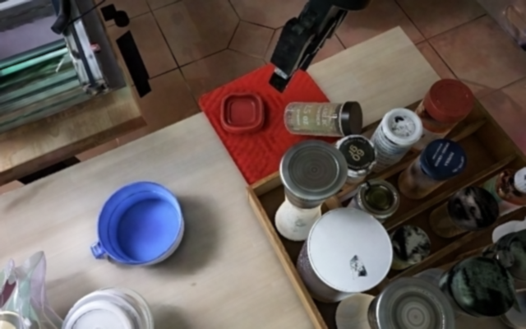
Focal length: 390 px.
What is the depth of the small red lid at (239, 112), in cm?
61.3
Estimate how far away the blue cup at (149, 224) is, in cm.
50.7
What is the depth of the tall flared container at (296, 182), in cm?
36.8
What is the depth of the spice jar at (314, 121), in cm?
54.8
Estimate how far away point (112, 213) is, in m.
0.535
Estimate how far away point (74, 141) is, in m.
0.664
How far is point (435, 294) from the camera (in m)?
0.331
